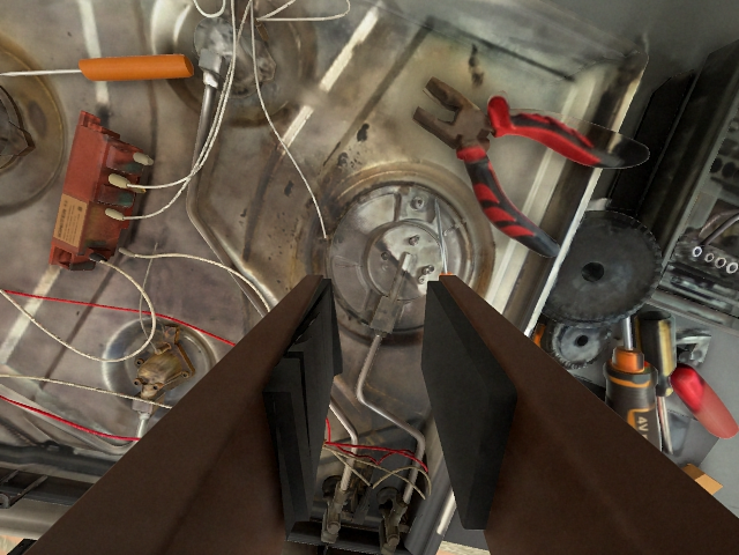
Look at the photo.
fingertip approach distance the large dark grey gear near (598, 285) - 0.13 m
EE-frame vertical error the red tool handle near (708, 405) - 0.17 m down
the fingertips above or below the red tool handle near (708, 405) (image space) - above
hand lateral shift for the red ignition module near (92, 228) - 0.19 m to the left
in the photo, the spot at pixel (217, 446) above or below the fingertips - below
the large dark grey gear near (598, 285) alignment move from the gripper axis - 0.17 m to the right; 0.04 m down
